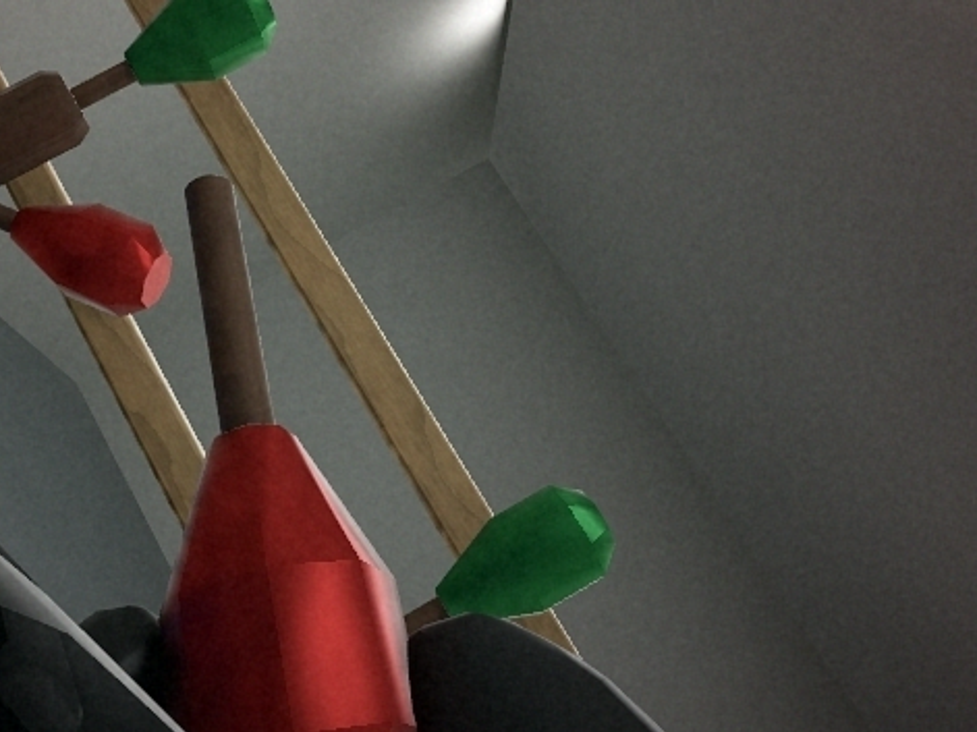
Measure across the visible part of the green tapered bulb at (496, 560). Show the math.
True size ≈ 1.4 cm
Opposite edges: (479, 531), (528, 615)
Size in the image = √((528 - 479)² + (615 - 531)²) = 97 px
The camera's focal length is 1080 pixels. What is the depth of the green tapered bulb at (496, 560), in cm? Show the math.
Distance = focal length · true size / size in the image = 1080 · 1.4 / 97 = 15.6 cm
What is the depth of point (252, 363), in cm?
7.9
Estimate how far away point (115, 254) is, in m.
0.17
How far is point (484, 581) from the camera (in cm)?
15.3
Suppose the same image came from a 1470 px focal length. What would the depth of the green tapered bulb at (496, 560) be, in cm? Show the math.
Distance = focal length · true size / size in the image = 1470 · 1.4 / 97 = 21.2 cm
